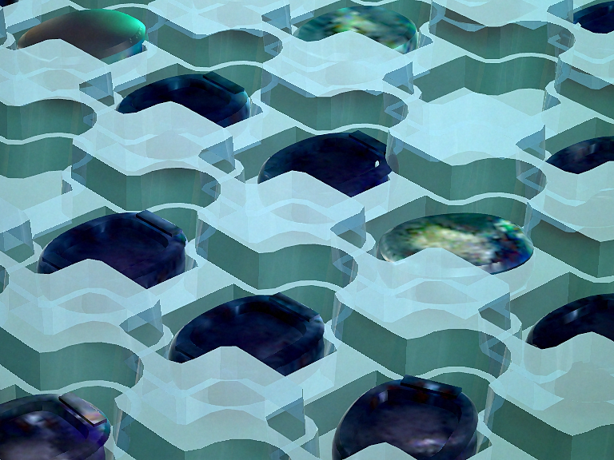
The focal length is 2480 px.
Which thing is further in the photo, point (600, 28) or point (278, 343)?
point (600, 28)

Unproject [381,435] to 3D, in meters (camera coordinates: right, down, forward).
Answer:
(0.013, 0.037, 0.442)

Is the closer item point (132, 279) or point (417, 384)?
point (417, 384)

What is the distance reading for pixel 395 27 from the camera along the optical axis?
58.0 centimetres

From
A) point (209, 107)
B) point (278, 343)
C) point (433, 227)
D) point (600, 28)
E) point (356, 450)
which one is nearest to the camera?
point (356, 450)

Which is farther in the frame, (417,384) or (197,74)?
(197,74)

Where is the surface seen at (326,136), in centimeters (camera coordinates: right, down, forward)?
(0.4, -2.0, 53.5)

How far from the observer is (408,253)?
49.2cm

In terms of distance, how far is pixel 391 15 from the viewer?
58.6 centimetres

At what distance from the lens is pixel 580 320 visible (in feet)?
1.560

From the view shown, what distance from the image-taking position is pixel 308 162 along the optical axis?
1.735 ft

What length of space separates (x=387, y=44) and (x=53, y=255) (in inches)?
4.63

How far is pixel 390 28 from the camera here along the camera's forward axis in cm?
58.0

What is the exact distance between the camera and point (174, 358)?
462mm

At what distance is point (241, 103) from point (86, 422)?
126 millimetres

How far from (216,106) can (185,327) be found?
3.68 inches

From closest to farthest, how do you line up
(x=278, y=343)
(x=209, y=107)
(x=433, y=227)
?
(x=278, y=343) < (x=433, y=227) < (x=209, y=107)

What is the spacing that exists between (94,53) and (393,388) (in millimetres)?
148

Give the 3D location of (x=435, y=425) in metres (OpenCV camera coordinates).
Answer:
(0.023, 0.035, 0.445)

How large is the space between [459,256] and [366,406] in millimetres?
55

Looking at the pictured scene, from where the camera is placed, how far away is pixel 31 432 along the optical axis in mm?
442

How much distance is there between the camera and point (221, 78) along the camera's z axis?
0.557 m
